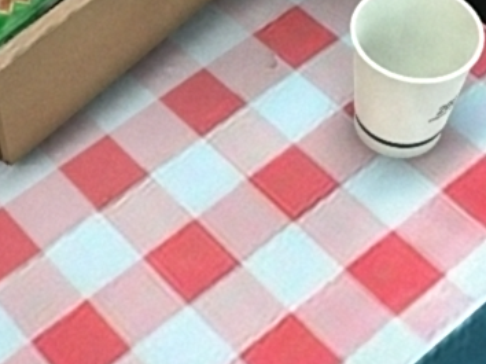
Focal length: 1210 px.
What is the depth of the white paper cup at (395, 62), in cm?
70.2
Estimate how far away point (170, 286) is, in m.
0.68
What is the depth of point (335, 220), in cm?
70.2
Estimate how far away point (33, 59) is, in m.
0.67
